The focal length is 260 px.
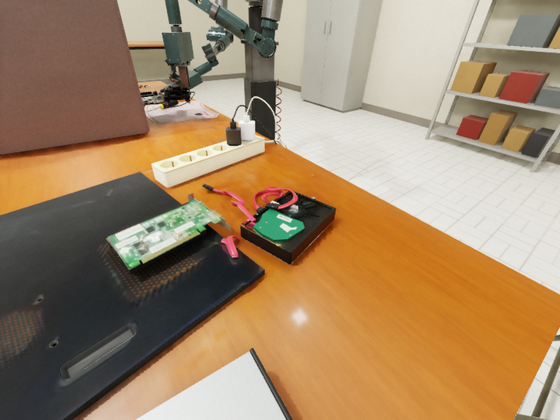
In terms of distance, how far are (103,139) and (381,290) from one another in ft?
2.683

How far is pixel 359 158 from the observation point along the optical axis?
2558 mm

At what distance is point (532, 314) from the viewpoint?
33.6 cm

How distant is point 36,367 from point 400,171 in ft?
8.275

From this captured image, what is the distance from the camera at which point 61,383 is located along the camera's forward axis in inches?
9.71

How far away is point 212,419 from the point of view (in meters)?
0.203

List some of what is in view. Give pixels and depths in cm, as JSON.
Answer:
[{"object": "white power strip", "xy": [170, 173], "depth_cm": 55.0}, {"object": "black phone charger", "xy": [236, 136], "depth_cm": 65.5}, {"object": "red sata cable", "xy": [238, 203], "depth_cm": 44.5}, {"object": "green expansion card", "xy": [127, 243], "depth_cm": 37.0}]

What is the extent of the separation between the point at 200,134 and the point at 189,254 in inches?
21.68

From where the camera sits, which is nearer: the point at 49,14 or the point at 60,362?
the point at 60,362

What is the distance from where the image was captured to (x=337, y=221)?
19.05 inches

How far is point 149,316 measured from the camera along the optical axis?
305 millimetres

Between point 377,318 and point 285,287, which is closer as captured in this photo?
point 377,318

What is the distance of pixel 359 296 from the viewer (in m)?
0.350

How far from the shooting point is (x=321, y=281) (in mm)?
370

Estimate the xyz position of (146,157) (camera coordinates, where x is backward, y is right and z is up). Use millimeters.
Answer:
(-683, -345, 137)

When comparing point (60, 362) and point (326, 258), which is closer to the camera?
point (60, 362)

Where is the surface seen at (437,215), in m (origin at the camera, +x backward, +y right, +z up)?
(-1.815, 1.083, -0.038)

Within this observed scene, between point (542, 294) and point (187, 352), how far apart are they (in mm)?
469
